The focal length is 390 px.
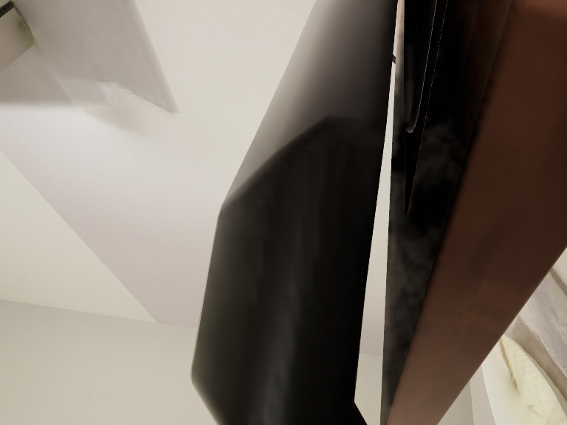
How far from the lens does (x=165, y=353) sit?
71.71 inches

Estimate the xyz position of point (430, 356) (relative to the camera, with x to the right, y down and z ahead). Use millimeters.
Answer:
(37, 36, 99)

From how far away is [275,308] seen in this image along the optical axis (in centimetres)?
2.2

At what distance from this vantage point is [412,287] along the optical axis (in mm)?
100

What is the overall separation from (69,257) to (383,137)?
173.2cm

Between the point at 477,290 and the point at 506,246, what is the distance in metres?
0.01

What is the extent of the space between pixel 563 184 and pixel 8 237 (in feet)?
5.89

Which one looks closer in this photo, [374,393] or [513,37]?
[513,37]

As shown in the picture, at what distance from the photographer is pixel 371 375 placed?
64.70 inches

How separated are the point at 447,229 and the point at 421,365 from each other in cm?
5.9

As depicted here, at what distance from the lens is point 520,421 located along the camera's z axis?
1.941 ft

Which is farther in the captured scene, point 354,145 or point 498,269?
point 498,269

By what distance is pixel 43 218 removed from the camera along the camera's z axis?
1.31 metres

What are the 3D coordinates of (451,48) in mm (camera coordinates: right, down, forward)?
(29, -28, 68)

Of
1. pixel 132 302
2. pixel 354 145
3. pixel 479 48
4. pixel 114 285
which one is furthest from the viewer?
pixel 132 302

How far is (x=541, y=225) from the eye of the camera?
56 millimetres

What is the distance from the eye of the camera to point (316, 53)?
3.1 cm
